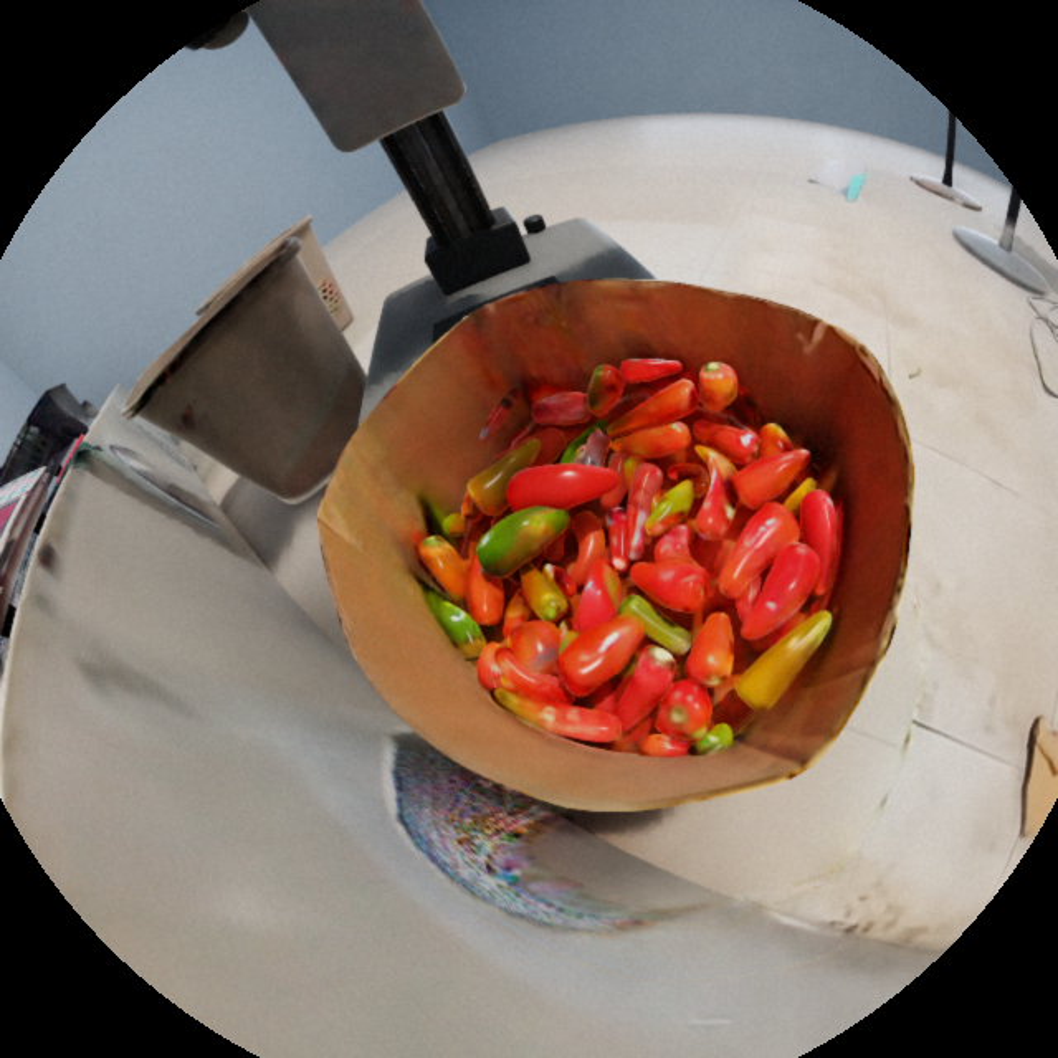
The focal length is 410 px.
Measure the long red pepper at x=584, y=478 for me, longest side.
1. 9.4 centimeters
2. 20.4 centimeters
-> 1.
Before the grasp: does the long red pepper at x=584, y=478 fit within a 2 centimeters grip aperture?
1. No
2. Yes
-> 1.
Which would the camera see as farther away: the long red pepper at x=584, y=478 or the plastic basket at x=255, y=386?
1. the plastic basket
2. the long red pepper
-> 1.
